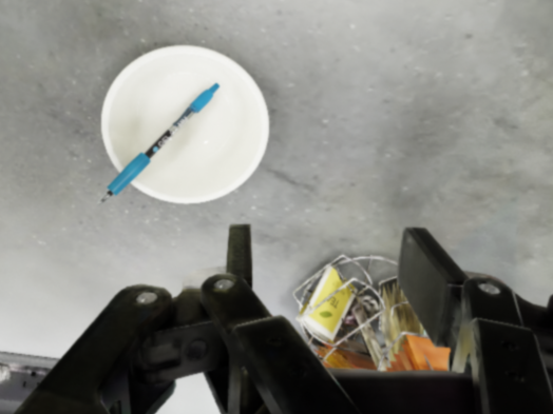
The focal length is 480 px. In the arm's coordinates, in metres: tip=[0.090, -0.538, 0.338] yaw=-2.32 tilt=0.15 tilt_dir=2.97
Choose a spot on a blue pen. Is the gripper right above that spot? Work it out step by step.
Blue pen: at (131, 168)
Spot straight below the gripper: (248, 64)
Error right in the picture ≈ -0.099 m
Error up in the picture ≈ -0.066 m
Picture right, in the arm's axes = (cos(yaw), sin(yaw)) = (cos(-2.32), sin(-2.32)) = (-0.681, -0.732)
Picture up, in the arm's axes = (-sin(yaw), cos(yaw)) = (0.732, -0.681)
Move = error right · picture right + error up · picture up = -0.099 · (-0.681, -0.732) + (-0.066) · (0.732, -0.681) = (0.019, 0.117) m
Goal = tip + move = (0.090, -0.538) + (0.019, 0.117) = (0.109, -0.421) m
Distance to move = √(0.019² + 0.117²) = 0.119 m
Lined up (within 0.02 m)? 0.119 ≥ 0.02, so no
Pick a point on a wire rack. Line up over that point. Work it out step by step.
Wire rack: at (367, 310)
Spot straight below the gripper: (248, 64)
Error right in the picture ≈ 0.144 m
Error up in the picture ≈ -0.280 m
Picture right, in the arm's axes = (cos(yaw), sin(yaw)) = (cos(-2.32), sin(-2.32)) = (-0.681, -0.732)
Picture up, in the arm's axes = (-sin(yaw), cos(yaw)) = (0.732, -0.681)
Move = error right · picture right + error up · picture up = 0.144 · (-0.681, -0.732) + (-0.280) · (0.732, -0.681) = (-0.303, 0.085) m
Goal = tip + move = (0.090, -0.538) + (-0.303, 0.085) = (-0.213, -0.453) m
Distance to move = √((-0.303)² + 0.085²) = 0.315 m
Already lined up (within 0.02 m)? 0.315 ≥ 0.02, so no
